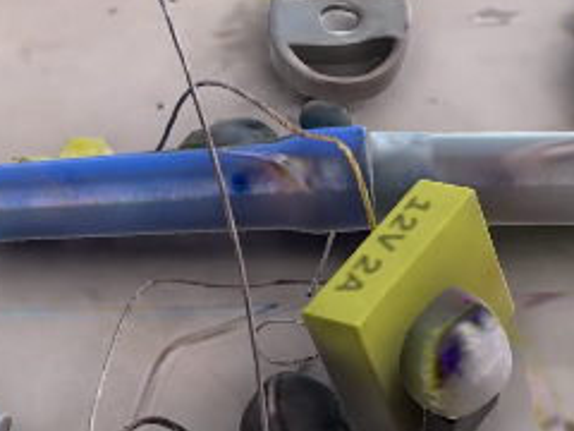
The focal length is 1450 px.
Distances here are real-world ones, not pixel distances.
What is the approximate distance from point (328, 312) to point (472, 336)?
0.92 inches

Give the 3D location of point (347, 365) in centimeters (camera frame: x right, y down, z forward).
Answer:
(1.0, 2.4, 23.2)

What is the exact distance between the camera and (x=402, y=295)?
0.230 m

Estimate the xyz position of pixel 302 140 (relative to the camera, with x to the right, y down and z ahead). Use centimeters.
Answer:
(0.3, -1.4, 26.4)

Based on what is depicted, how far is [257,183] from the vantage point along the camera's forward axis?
0.262 metres

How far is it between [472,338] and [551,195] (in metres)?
0.043

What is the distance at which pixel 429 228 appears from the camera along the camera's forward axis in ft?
0.770

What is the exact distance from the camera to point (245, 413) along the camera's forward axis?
246mm

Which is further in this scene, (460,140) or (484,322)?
(460,140)

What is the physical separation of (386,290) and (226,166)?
0.049 meters

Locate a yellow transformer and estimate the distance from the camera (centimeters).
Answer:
(443, 298), 23.7 centimeters

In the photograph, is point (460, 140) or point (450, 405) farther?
point (460, 140)

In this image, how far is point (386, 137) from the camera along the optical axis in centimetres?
26.6

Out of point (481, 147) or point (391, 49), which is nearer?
point (481, 147)

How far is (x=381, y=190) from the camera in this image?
0.858 feet

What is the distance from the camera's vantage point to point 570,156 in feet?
0.856

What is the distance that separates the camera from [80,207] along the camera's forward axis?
0.265 meters
